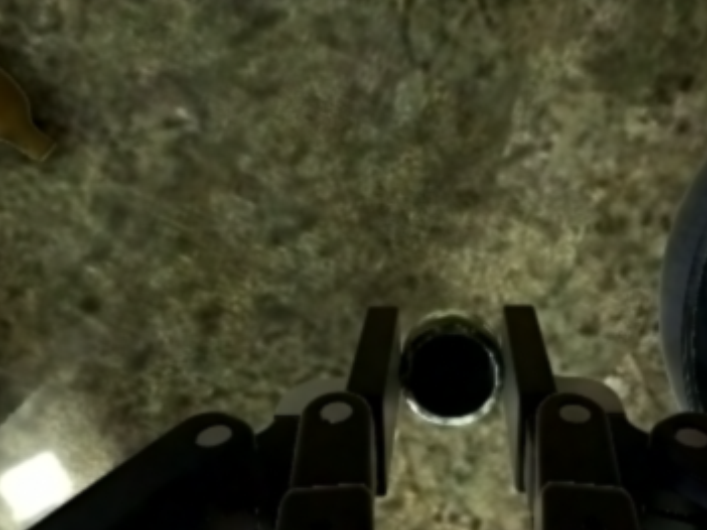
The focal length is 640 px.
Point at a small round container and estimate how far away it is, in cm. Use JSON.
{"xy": [470, 373], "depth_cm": 15.1}
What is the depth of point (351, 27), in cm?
24.3
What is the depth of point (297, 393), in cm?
11.9
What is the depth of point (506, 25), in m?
0.245
